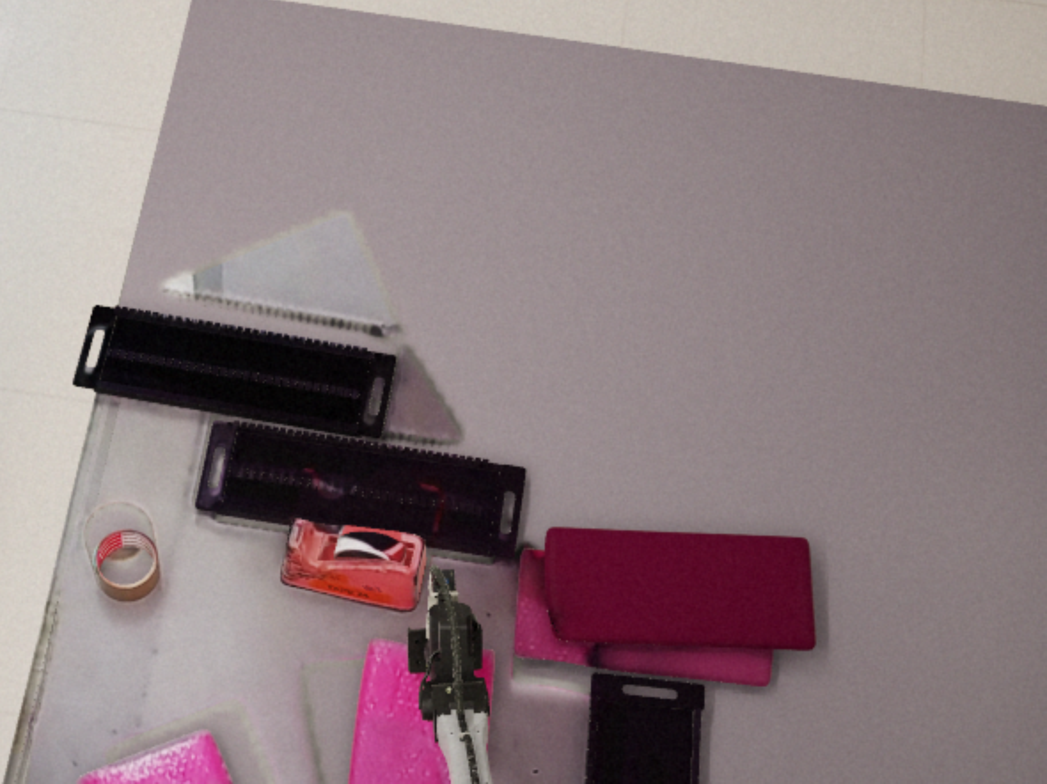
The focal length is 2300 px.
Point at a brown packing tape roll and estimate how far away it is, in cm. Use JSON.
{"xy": [125, 534], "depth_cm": 322.7}
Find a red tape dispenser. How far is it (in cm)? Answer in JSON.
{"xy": [352, 582], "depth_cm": 319.4}
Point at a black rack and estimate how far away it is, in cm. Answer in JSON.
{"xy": [375, 495], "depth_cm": 328.9}
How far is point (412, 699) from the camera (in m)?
3.12
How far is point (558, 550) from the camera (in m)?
3.22
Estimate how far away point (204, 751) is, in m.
3.08
